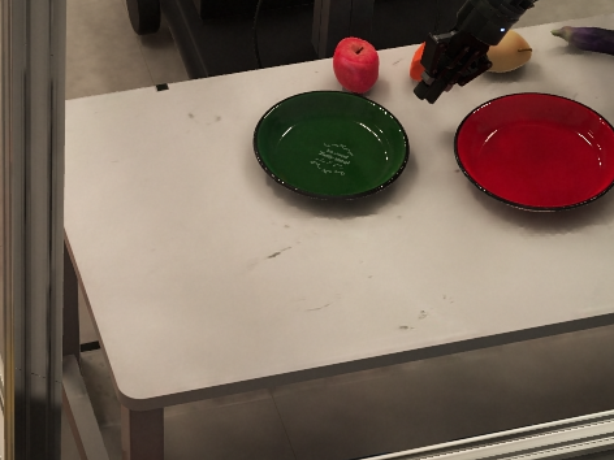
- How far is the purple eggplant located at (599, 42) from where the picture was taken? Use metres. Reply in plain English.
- 4.60 m from the camera.
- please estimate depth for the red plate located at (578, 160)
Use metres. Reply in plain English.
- Maybe 4.44 m.
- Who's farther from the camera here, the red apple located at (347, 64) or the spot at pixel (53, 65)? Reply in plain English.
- The red apple located at (347, 64) is the farther one.
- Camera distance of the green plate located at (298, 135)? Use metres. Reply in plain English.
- 4.44 m, roughly.
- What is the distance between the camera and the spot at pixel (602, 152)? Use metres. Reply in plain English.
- 4.44 m.
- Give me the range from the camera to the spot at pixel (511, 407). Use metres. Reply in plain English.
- 4.82 m or so.
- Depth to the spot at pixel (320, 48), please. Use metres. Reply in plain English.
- I'd say 5.15 m.
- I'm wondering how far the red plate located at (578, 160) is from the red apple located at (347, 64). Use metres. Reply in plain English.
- ~0.36 m
